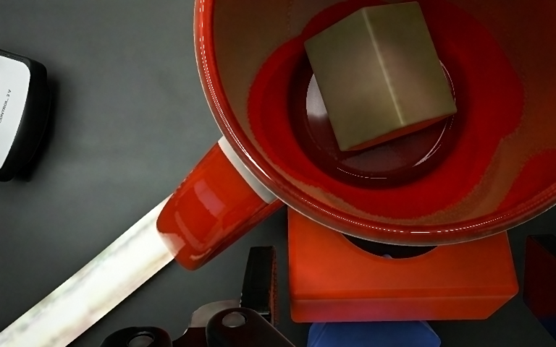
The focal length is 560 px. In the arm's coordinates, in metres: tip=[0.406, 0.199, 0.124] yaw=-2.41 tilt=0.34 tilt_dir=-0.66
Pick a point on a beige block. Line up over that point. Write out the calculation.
Beige block: pixel (384, 82)
Going straight down, the gripper lands at: (379, 243)
Offset right in the image ≈ 0.000 m
Offset up in the image ≈ 0.054 m
Image right, in the arm's axes = (cos(yaw), sin(yaw)) = (cos(-2.41), sin(-2.41)) = (-0.744, -0.668)
Image up, in the arm's axes = (-sin(yaw), cos(yaw)) = (0.668, -0.744)
Move = offset right · image right + offset up · image up = 0.000 · (-0.744, -0.668) + 0.054 · (0.668, -0.744) = (0.036, -0.040) m
New position = tip + move = (0.406, 0.199) + (0.036, -0.040) = (0.442, 0.159) m
Distance to move = √(0.036² + (-0.040)²) = 0.054 m
Lined up before the move (within 0.02 m)? 0.054 ≥ 0.02, so no
